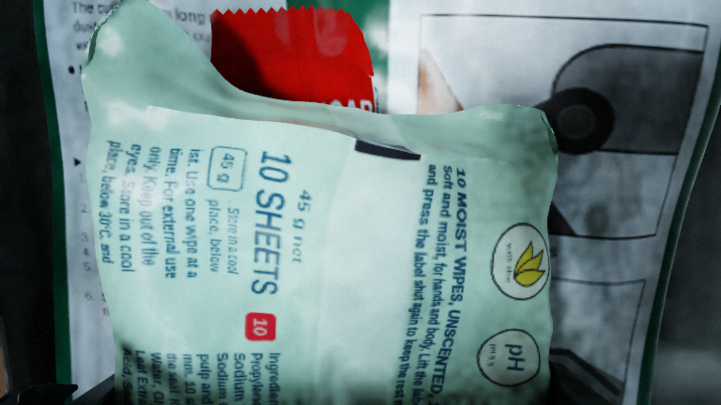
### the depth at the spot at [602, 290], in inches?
3.8 in

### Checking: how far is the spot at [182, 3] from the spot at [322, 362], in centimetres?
7.1 cm

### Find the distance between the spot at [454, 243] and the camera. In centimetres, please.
7.7 cm

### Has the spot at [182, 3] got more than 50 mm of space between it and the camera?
Yes

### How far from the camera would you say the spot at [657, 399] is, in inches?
4.5 in

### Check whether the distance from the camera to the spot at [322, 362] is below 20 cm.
Yes

